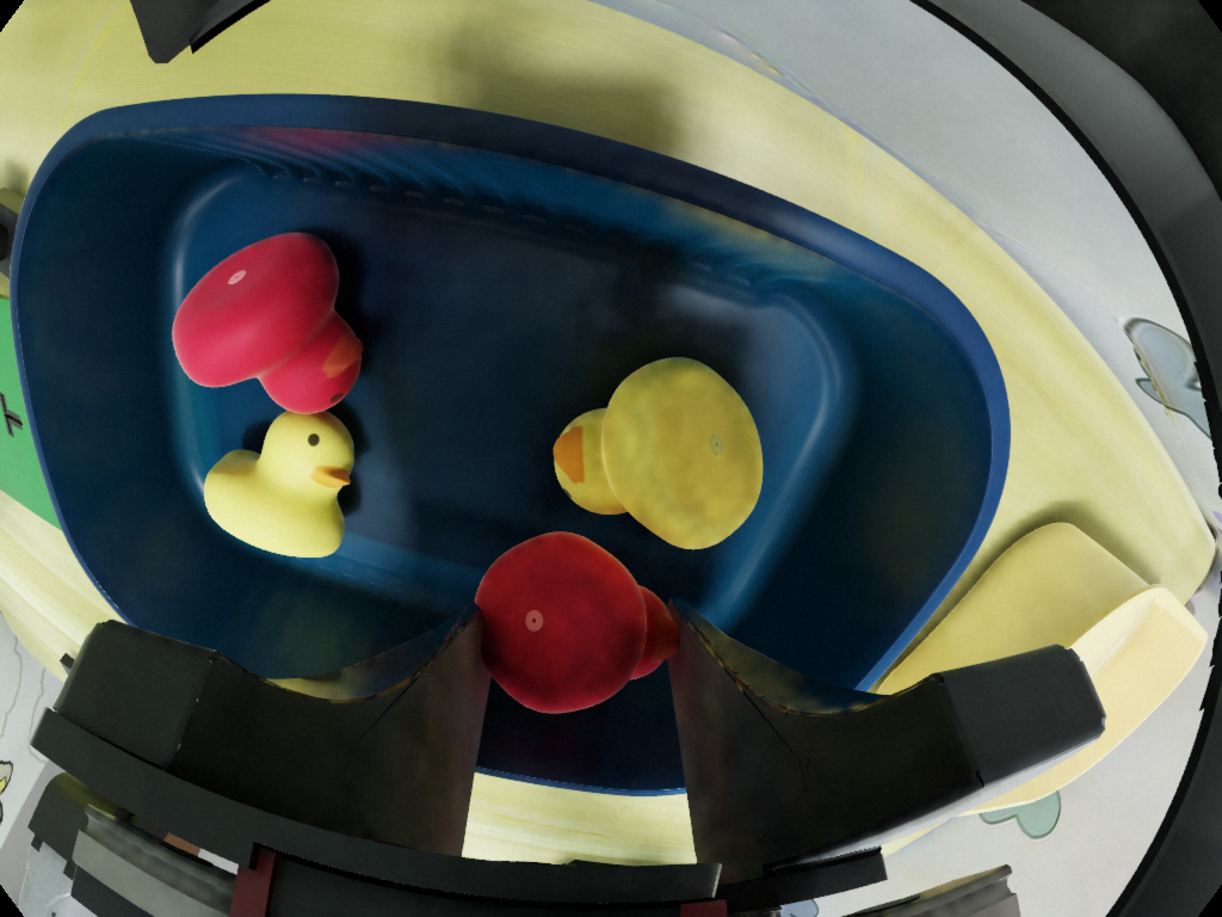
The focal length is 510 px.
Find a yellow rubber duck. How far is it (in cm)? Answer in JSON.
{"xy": [665, 439], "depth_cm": 10.1}
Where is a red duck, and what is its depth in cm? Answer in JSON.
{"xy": [582, 620], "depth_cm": 10.8}
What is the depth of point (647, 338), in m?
0.129
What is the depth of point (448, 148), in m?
0.061
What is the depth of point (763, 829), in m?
0.061
